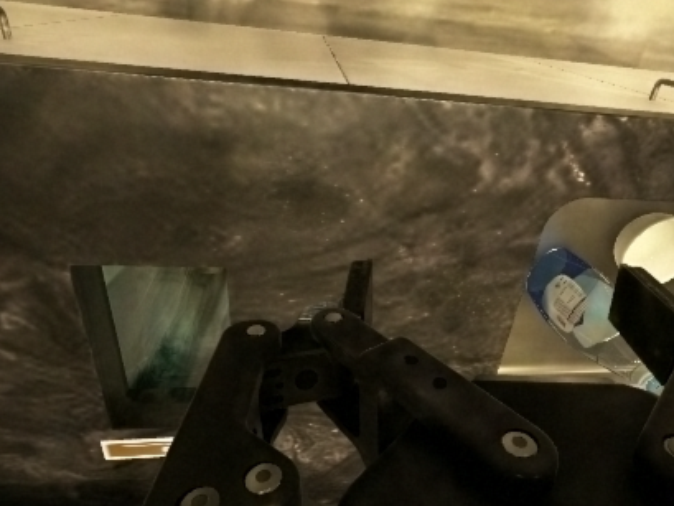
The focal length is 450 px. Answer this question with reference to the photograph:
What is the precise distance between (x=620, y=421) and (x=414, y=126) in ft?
1.169

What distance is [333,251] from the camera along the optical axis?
46.3cm

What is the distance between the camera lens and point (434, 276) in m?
0.487

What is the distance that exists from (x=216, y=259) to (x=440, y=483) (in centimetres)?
41.2

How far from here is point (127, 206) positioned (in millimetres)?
427

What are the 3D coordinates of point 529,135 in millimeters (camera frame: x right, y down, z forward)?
(187, -112, 414)

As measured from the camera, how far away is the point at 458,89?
51.1 cm

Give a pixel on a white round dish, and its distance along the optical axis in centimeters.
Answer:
(645, 244), 64.8 centimeters

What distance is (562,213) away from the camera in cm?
62.1

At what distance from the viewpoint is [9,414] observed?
541 millimetres

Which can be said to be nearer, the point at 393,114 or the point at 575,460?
the point at 575,460

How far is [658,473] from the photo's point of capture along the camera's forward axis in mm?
64

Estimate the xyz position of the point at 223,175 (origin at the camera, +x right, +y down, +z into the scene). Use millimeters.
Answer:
(-100, -70, 417)

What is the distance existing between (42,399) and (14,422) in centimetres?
5.1

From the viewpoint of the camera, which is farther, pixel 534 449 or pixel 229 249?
pixel 229 249

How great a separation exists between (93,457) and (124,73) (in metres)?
0.470

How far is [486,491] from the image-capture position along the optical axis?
6.9 centimetres

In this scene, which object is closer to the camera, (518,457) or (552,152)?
(518,457)
